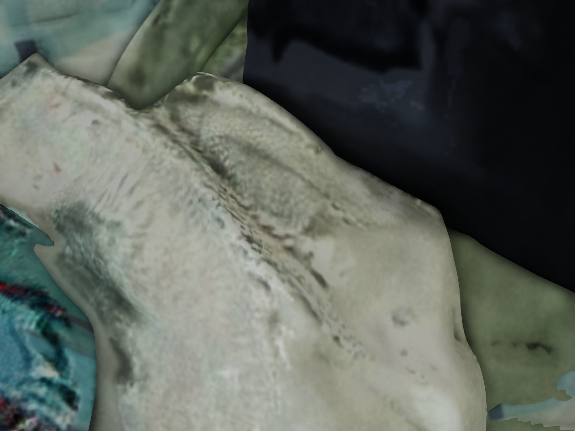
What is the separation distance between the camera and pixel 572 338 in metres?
0.58

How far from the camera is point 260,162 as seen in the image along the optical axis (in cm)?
52.0

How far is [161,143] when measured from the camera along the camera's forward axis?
1.750 feet

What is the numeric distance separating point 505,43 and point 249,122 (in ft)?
0.49

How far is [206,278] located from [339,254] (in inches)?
2.92

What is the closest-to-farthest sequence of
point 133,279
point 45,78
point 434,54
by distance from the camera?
point 434,54 → point 133,279 → point 45,78

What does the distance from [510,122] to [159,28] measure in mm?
221

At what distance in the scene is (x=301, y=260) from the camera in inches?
19.90

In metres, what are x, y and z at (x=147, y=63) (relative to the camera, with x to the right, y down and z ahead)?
(-0.086, -0.093, 0.570)

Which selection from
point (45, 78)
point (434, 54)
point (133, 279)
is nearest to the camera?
point (434, 54)

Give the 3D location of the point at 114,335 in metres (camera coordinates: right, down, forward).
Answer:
(-0.098, 0.068, 0.529)

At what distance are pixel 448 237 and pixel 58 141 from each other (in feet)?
0.79

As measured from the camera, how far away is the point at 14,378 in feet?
1.71

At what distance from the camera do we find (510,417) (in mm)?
584

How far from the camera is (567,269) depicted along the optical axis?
56.1cm

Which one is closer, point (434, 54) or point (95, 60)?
point (434, 54)

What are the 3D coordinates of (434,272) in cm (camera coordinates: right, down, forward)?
(8.4, 3.2, 53.1)

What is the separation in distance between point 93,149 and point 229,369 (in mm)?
159

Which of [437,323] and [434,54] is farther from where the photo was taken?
[437,323]

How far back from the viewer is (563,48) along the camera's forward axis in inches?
19.90

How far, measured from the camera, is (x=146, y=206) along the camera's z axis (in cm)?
52.3

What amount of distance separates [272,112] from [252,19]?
0.187ft

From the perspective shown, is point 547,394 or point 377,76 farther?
point 547,394
